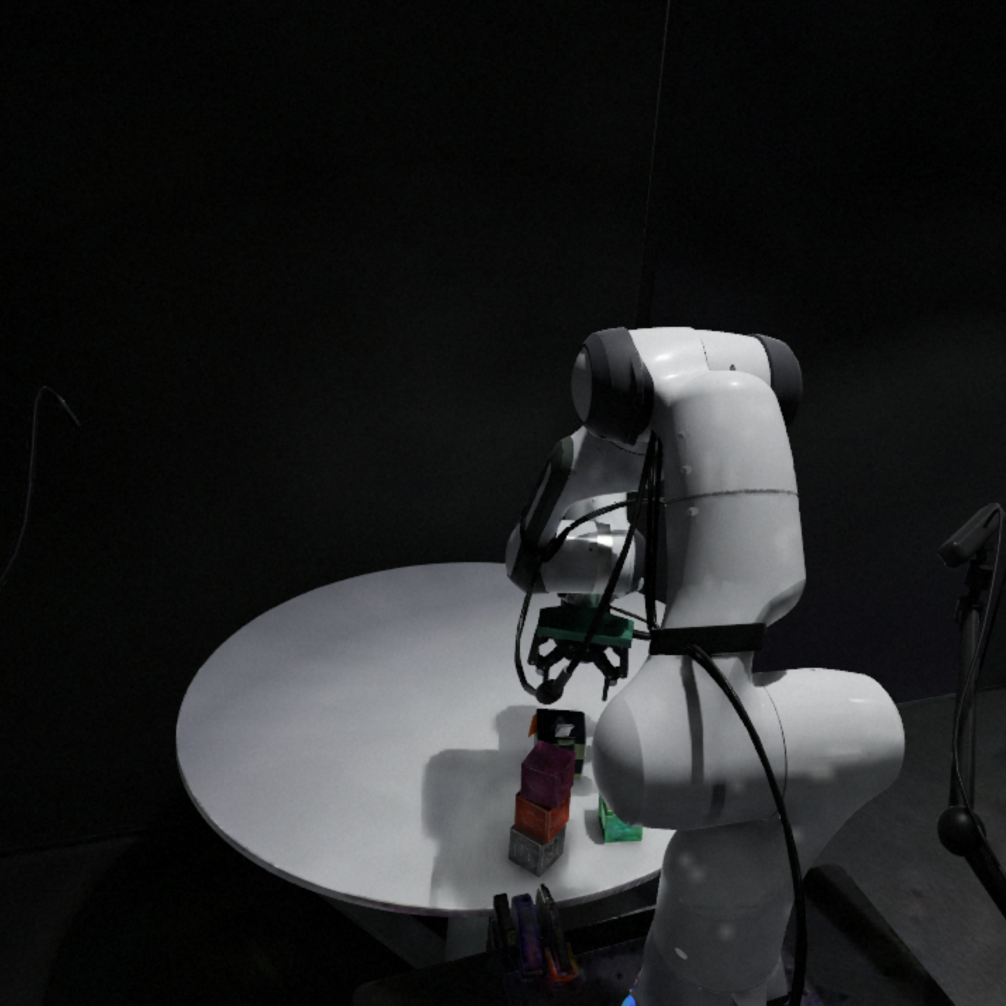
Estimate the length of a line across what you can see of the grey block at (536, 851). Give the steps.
Real size ≈ 7.4 cm
Endpoints: (508, 851), (563, 851)
Size in the image = 563 − 508 = 55 px
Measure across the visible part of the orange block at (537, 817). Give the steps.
Real size ≈ 7.3 cm
Endpoints: (514, 817), (568, 817)
Size in the image = 568 − 514 = 54 px
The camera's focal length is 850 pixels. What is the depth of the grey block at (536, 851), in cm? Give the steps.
Distance = focal length × real size / size in the image = 850 × 7.4 / 55 = 114.4 cm
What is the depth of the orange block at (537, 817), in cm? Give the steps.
Distance = focal length × real size / size in the image = 850 × 7.3 / 54 = 114.9 cm
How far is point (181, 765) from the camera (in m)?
1.234
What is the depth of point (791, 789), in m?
0.622
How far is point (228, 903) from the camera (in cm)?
187.6
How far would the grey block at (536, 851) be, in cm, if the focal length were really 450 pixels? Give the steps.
Distance = focal length × real size / size in the image = 450 × 7.4 / 55 = 60.5 cm
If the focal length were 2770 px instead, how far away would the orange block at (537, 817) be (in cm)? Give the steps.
Distance = focal length × real size / size in the image = 2770 × 7.3 / 54 = 374.5 cm
